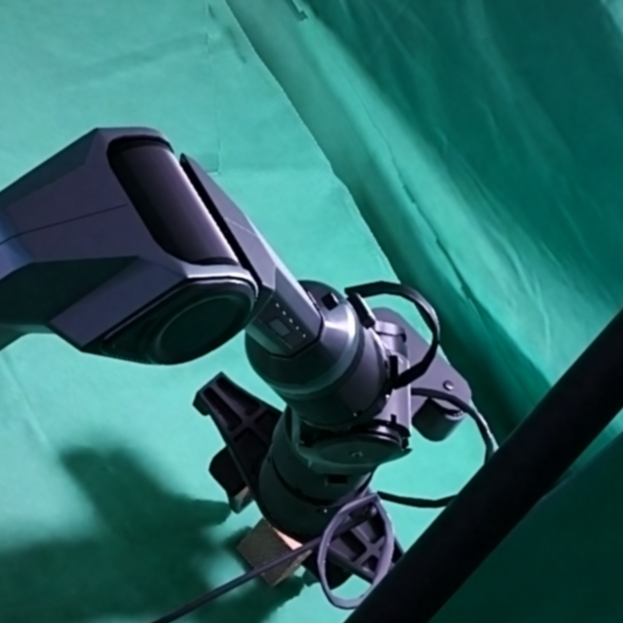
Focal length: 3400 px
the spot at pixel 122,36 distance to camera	2.24 m
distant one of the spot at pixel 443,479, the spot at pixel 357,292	the spot at pixel 443,479
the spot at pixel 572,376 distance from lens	1.11 m
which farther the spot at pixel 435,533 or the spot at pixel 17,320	the spot at pixel 17,320
